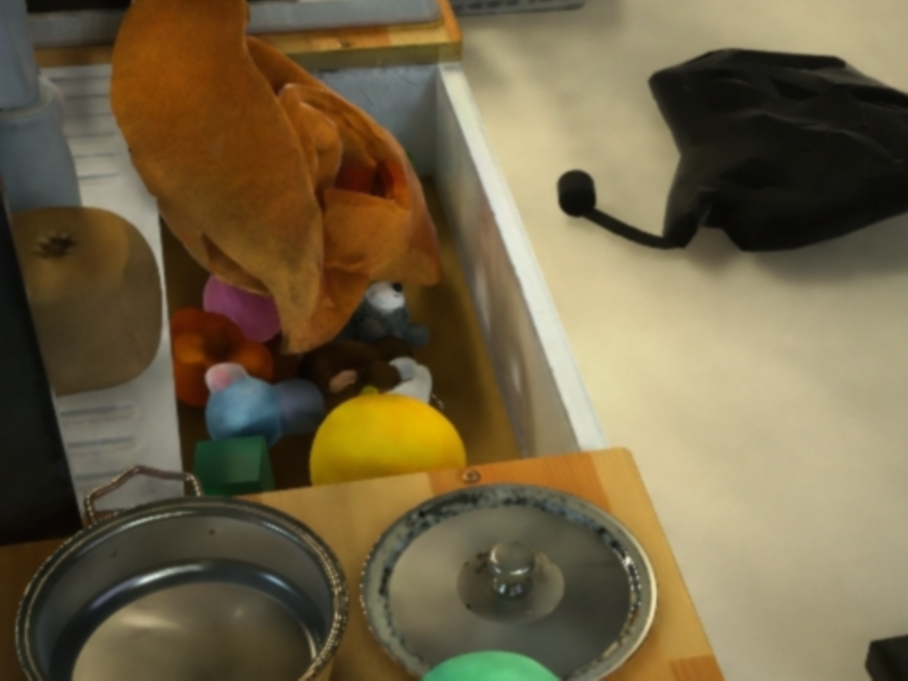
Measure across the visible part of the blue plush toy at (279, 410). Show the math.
Real size ≈ 5.0 cm
Edge pixels: (208, 399), (322, 417)
Size in pixels = √((322 - 208)² + (417 - 399)²) = 115 px
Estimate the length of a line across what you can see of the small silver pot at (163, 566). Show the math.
Real size ≈ 9.6 cm
Edge pixels: (35, 573), (344, 573)
Size in pixels = 344 - 35 = 309 px
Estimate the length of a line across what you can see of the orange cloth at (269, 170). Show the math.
Real size ≈ 17.1 cm
Edge pixels: (126, 12), (369, 280)
Size in pixels = √((369 - 126)² + (280 - 12)²) = 362 px
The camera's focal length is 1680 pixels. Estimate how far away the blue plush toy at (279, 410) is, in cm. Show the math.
Depth = focal length × real size / size in pixels = 1680 × 5.0 / 115 = 73.0 cm
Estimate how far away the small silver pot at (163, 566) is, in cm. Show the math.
Depth = focal length × real size / size in pixels = 1680 × 9.6 / 309 = 52.2 cm
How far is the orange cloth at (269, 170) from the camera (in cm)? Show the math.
Depth = focal length × real size / size in pixels = 1680 × 17.1 / 362 = 79.4 cm
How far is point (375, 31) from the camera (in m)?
0.885
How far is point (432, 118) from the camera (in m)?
0.904
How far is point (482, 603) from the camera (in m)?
0.559
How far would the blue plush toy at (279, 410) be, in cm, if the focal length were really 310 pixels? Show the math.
Depth = focal length × real size / size in pixels = 310 × 5.0 / 115 = 13.5 cm
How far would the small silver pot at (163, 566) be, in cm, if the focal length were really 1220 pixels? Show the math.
Depth = focal length × real size / size in pixels = 1220 × 9.6 / 309 = 37.9 cm
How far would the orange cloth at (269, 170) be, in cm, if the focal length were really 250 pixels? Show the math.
Depth = focal length × real size / size in pixels = 250 × 17.1 / 362 = 11.8 cm
